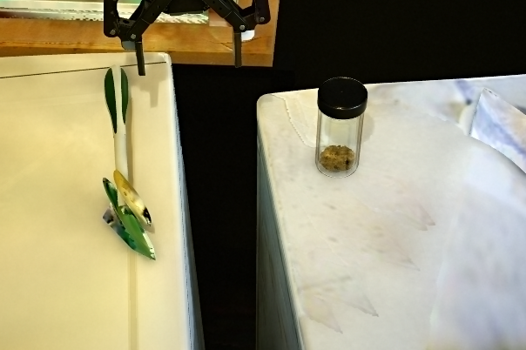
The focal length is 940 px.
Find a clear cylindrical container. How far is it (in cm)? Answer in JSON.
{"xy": [332, 156], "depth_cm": 97.9}
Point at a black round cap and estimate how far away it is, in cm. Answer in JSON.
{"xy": [345, 98], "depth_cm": 93.8}
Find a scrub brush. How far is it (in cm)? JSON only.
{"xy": [120, 209], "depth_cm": 85.5}
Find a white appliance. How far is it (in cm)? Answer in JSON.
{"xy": [40, 64], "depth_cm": 104.9}
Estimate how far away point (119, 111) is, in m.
0.919
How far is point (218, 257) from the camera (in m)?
2.008
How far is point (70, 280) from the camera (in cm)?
83.2
